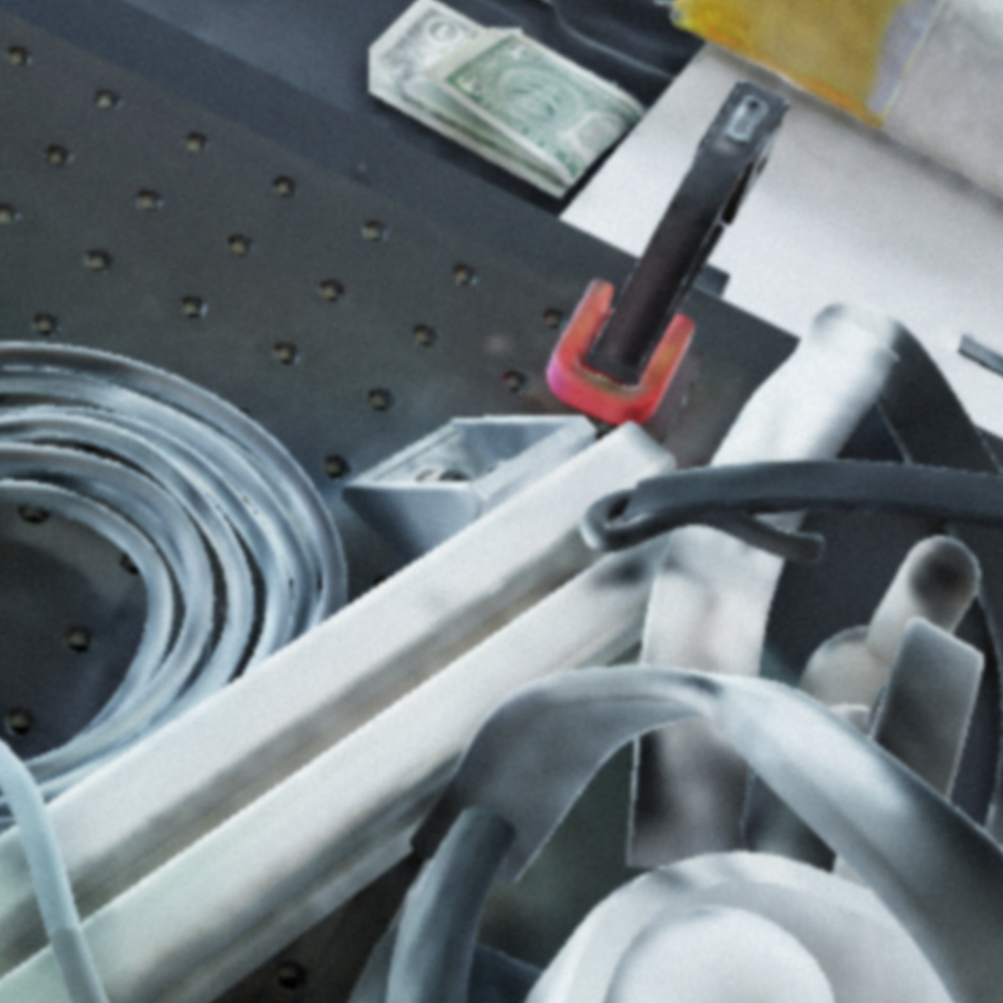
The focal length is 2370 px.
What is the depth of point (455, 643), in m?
0.50
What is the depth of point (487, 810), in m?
0.45
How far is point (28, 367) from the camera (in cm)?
54.1
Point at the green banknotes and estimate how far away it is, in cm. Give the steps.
Position in the image: (498, 105)
Edge pixels: (388, 28), (603, 152)
Apparent span = sqrt((603 - 388)^2 + (152 - 28)^2) = 248 px
True span ≈ 8.8 cm
Distance = focal length * true span / apparent span = 2370 * 8.8 / 248 = 84.1 cm
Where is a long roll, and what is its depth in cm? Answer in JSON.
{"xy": [974, 42], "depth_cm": 80.8}
